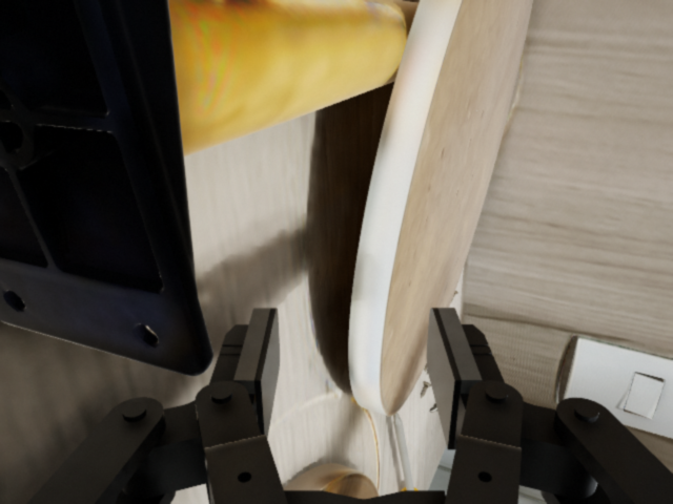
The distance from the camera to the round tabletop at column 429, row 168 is 22 centimeters.
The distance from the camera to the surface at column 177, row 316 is 9 centimeters.
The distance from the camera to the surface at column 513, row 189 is 47 centimeters.
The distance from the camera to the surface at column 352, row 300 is 22 centimeters.
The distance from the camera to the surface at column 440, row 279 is 33 centimeters.
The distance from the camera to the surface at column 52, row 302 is 10 centimeters.
